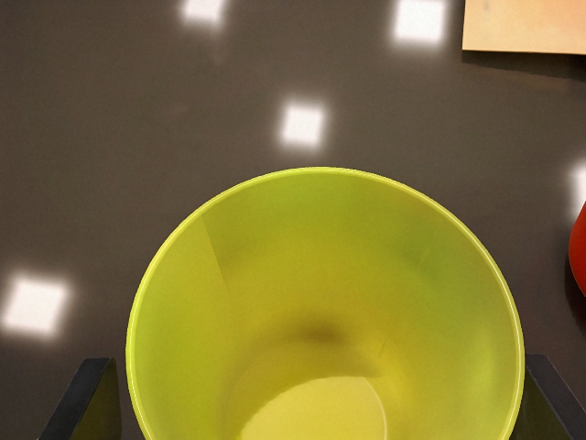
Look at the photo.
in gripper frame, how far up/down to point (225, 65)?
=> up by 57 millimetres
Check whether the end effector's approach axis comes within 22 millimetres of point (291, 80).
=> no
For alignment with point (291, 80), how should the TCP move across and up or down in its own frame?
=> left by 5 millimetres / up by 51 millimetres
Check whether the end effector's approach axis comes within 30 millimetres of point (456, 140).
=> no
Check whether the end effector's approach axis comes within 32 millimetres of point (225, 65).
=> no
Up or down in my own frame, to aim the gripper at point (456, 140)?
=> up
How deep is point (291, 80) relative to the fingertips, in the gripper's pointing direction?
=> about 128 millimetres
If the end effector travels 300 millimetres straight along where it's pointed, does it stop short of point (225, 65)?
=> no
